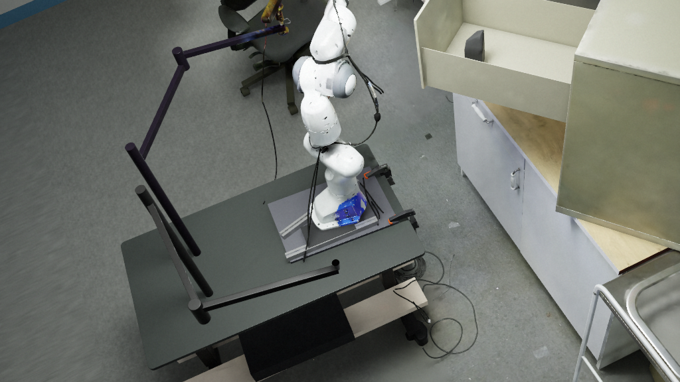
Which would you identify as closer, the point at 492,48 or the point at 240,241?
the point at 492,48

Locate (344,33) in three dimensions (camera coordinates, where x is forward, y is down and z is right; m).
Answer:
(2.310, -0.495, 0.014)

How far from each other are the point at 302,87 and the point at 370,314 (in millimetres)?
1348

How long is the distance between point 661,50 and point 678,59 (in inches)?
2.02

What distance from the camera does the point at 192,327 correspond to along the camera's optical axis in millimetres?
2729

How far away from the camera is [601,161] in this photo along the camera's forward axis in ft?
7.516

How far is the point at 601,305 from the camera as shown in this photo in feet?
9.096

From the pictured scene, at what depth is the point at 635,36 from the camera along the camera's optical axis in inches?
78.77

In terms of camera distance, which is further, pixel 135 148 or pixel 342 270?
pixel 342 270

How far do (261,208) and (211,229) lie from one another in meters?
0.217

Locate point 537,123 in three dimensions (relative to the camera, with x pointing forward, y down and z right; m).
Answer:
(2.862, -0.262, 0.767)

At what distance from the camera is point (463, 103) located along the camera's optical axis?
129.49 inches

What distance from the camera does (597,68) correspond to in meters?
2.004

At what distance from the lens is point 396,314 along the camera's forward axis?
3341 mm

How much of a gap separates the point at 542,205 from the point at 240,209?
3.982ft

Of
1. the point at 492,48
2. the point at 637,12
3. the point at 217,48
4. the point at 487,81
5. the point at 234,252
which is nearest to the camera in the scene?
the point at 637,12

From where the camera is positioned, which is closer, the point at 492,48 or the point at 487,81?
the point at 487,81

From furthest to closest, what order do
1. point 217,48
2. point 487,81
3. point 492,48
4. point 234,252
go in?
point 234,252 > point 217,48 > point 492,48 > point 487,81

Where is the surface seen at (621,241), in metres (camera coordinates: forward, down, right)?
(2.508, 0.171, 0.957)

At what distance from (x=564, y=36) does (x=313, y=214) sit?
1.129 metres

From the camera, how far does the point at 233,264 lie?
2860 mm

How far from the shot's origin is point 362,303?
3403 millimetres

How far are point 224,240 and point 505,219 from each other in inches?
52.56
